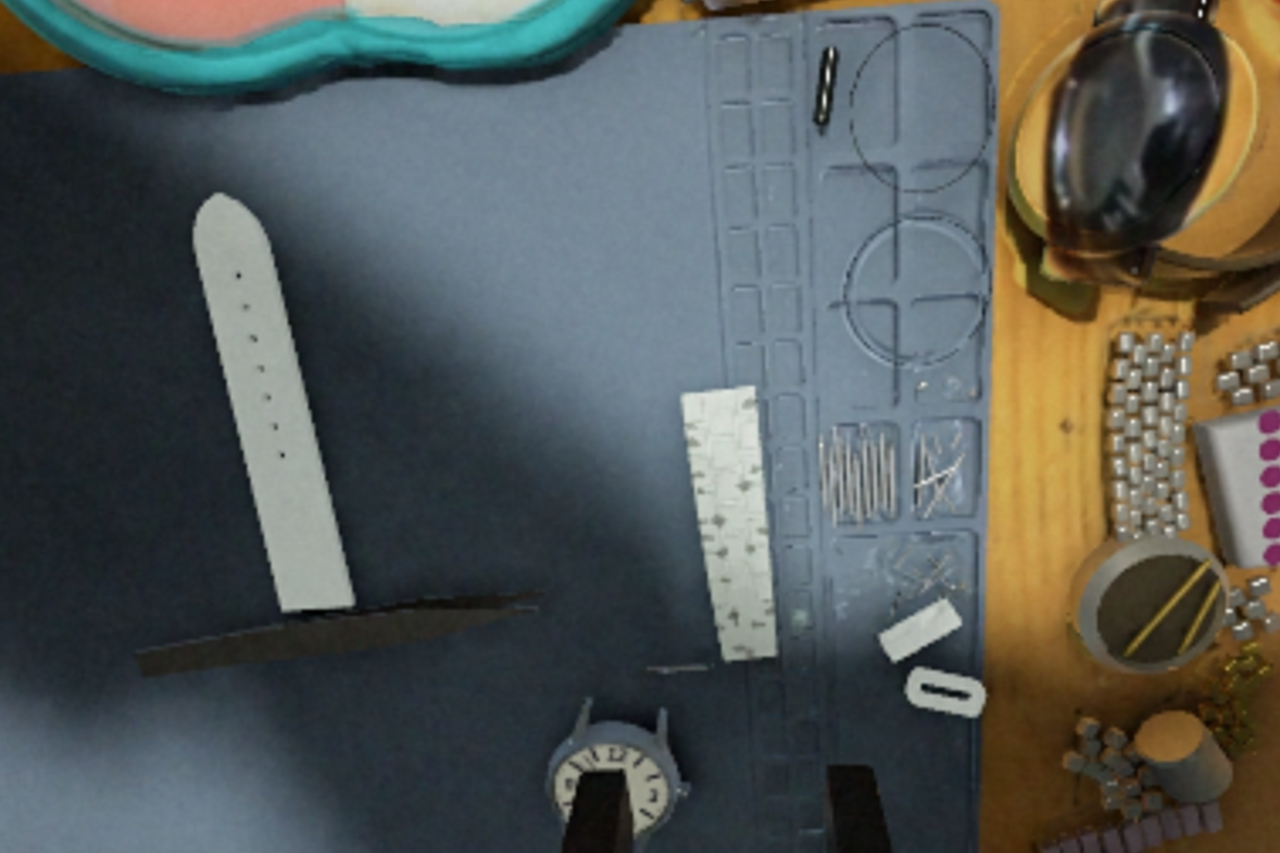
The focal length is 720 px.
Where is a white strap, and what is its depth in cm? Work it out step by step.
Pixel: (289, 495)
Edges: (219, 193), (318, 608)
Size in pixels = sqrt((318 - 219)^2 + (608 - 193)^2) = 427 px
Actual size: about 9.9 cm
Distance from the camera = focal length * actual size / size in pixels = 720 * 9.9 / 427 = 16.7 cm
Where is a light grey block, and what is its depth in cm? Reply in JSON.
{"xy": [1278, 512], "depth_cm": 17.2}
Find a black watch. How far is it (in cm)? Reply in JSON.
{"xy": [1166, 69], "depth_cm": 13.2}
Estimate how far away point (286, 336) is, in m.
0.165
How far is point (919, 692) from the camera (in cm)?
19.2
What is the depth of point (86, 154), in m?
0.158
